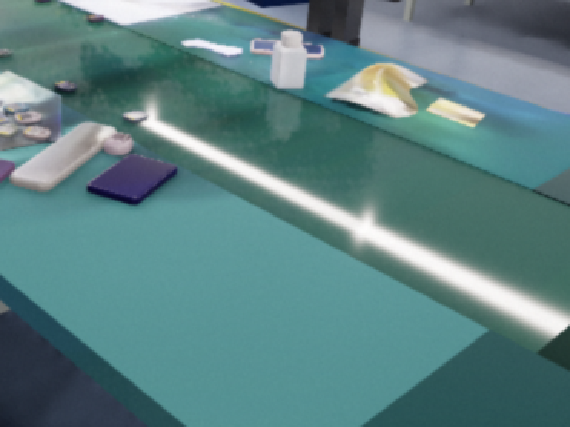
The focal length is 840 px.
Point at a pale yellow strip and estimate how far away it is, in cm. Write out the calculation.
Location: (464, 117)
Edges: (433, 104), (480, 121)
Span in the image = sqrt((480 - 433)**2 + (121 - 104)**2) = 50 px
Actual span ~ 9.9 cm
Depth = focal length * actual span / span in the image = 840 * 9.9 / 50 = 166.3 cm
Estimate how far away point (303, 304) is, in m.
0.983
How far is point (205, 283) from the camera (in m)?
1.011
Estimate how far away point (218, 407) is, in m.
0.818
